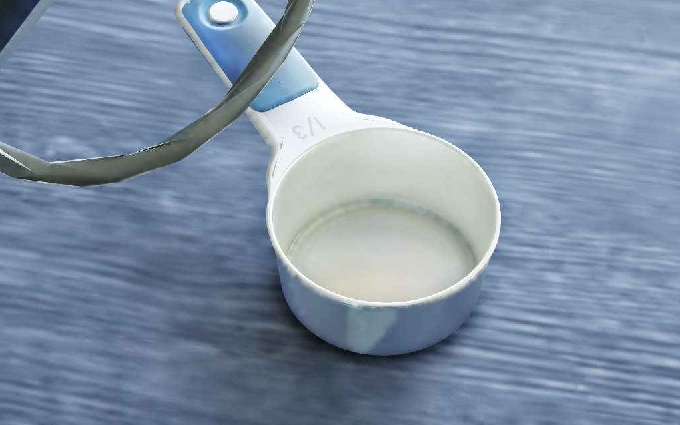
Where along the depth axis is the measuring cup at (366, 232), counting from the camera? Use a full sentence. From where the picture was taken, the measuring cup at (366, 232) is about 78.4cm away.
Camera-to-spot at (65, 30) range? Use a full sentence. The distance between the lens and the spot at (65, 30) is 83.6cm.
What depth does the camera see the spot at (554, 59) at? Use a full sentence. Along the camera's viewing axis, the spot at (554, 59) is 83.1cm out.
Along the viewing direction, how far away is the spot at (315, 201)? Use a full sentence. From the look of it, the spot at (315, 201) is 78.2cm from the camera.
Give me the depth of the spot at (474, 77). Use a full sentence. From the look of it, the spot at (474, 77) is 82.6cm from the camera.
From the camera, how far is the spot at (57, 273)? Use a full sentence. The estimated depth of the spot at (57, 273) from the camera is 77.4cm.
